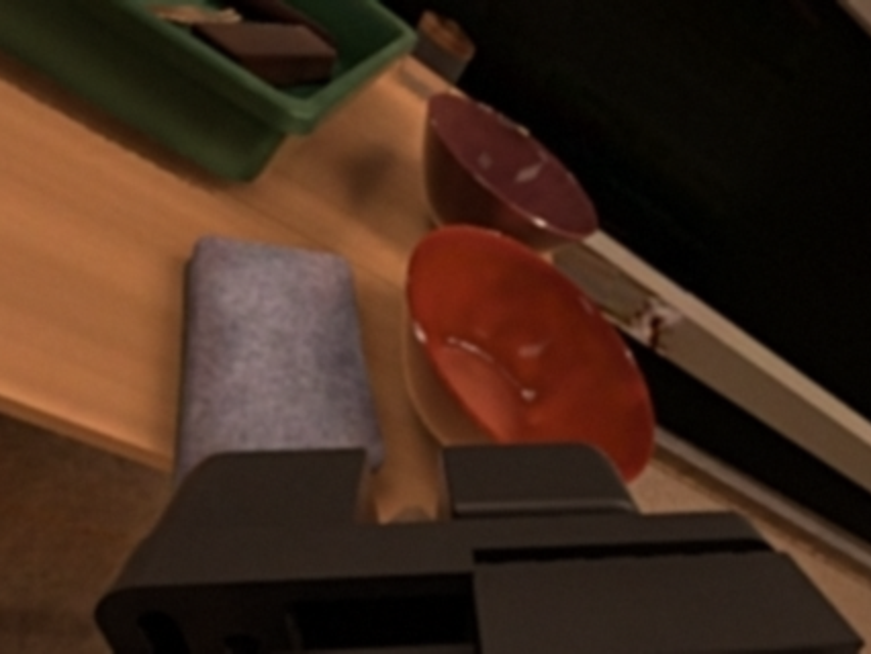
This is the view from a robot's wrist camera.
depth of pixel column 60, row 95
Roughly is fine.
Looks like 21 cm.
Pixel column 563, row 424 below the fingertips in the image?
Nope.
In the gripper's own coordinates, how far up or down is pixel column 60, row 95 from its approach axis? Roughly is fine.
Shift 14 cm up.
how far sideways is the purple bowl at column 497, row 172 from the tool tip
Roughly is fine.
Around 8 cm to the right.
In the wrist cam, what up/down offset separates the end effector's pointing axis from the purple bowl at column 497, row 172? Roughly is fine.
Should be 8 cm up.
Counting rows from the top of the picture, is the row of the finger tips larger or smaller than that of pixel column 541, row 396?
The row number is larger for the finger tips.
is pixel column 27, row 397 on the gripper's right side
Nope
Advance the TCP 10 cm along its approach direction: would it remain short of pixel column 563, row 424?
Nope
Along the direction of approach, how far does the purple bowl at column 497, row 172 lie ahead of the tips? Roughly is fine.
It's 29 cm.
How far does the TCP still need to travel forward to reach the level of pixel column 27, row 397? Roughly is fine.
Looks like 1 cm.
